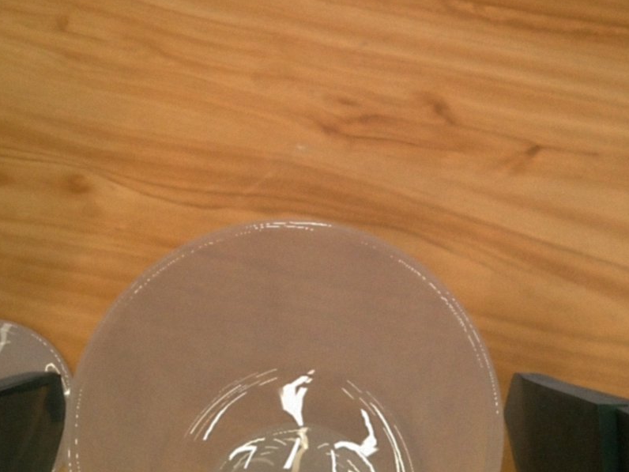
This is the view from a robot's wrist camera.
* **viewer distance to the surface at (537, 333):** 24.4 cm.
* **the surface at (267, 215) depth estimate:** 26.5 cm.
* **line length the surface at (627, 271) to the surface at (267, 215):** 12.7 cm.
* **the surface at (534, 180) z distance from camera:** 27.4 cm.
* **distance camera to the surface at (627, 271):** 25.6 cm.
